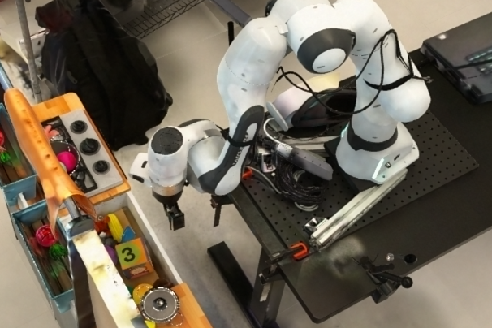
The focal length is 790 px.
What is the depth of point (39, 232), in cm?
191.8
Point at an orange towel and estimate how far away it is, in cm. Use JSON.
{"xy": [39, 149], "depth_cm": 165.0}
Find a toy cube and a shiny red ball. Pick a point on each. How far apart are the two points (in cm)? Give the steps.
Toy cube: pixel (137, 262), depth ~ 209.4 cm
Shiny red ball: pixel (48, 238), depth ~ 190.9 cm
Gap in the image plane ~ 21.0 cm
Depth gap = 209.4 - 190.9 = 18.5 cm
Straight-line distance = sqrt(gap in the image plane**2 + depth gap**2) = sqrt(21.0**2 + 18.5**2) = 28.0 cm
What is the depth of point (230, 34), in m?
2.13
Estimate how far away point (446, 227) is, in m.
2.06
